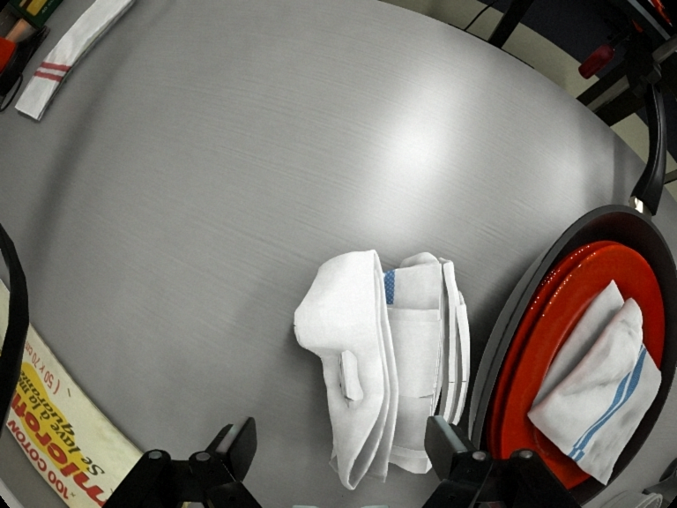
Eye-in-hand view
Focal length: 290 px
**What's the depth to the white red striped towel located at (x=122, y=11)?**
The white red striped towel located at (x=122, y=11) lies at roughly 227 millimetres from the camera.

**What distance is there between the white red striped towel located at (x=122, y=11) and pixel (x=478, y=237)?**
Going straight from the white red striped towel located at (x=122, y=11) to pixel (x=478, y=237) covers 557 millimetres.

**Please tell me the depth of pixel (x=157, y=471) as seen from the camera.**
The camera's distance to pixel (x=157, y=471) comes out to 64 millimetres.

